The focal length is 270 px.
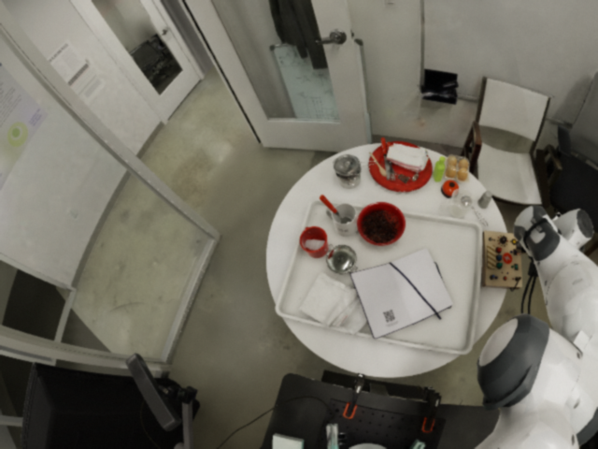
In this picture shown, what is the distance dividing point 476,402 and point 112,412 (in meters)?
1.881

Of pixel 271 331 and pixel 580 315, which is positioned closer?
pixel 580 315

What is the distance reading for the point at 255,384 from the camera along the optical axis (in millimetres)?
1422

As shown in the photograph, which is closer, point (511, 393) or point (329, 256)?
point (511, 393)

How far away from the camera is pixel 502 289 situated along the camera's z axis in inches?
27.00

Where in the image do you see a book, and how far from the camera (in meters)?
(414, 289), 0.759 meters

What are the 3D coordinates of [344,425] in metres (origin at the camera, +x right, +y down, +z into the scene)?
(0.112, 0.495, 0.521)

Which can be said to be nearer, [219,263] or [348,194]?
[348,194]

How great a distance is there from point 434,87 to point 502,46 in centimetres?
51.4

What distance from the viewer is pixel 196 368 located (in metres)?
1.554

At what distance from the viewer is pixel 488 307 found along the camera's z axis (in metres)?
0.678

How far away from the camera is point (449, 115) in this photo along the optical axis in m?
1.473

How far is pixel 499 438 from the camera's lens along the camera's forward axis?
137 mm

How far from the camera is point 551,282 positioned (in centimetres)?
25.5

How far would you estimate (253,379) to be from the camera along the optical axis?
144.2 centimetres

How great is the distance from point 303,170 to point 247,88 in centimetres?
77.0

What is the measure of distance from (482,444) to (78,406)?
1334mm

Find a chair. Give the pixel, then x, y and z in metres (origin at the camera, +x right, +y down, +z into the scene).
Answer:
(499, 167), at (1.187, -0.335, 1.241)

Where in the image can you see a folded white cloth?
[415,157]

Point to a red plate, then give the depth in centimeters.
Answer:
(424,176), 93.2 centimeters

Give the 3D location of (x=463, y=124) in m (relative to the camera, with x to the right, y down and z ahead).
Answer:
(1.122, -0.677, 1.483)
